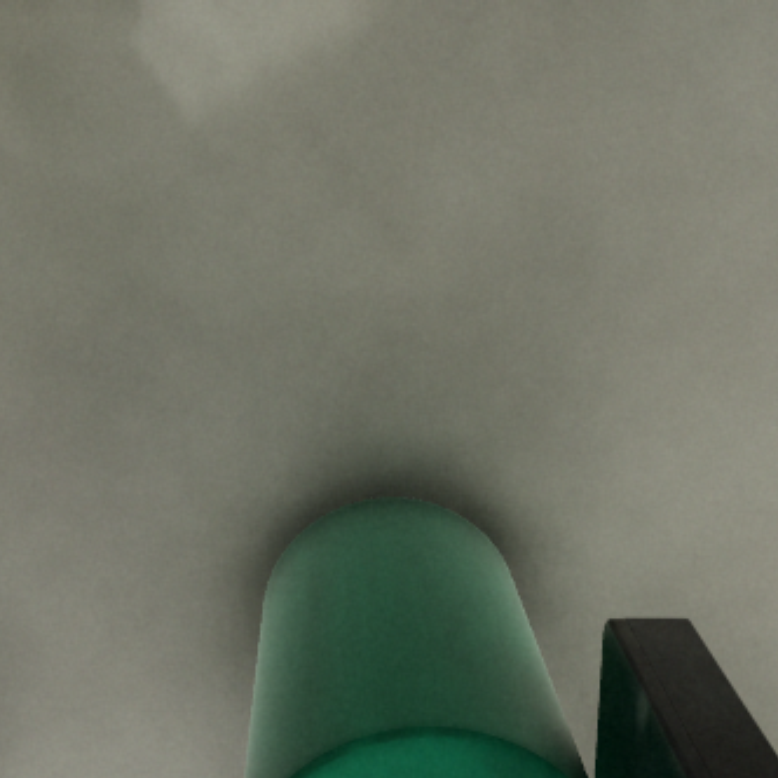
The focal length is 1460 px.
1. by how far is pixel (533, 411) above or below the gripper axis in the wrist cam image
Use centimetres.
1.6 up
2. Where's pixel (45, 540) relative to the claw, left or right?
left
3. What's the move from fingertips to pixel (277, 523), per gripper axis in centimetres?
0.1 to the left, 0.3 up, 4.2 forward
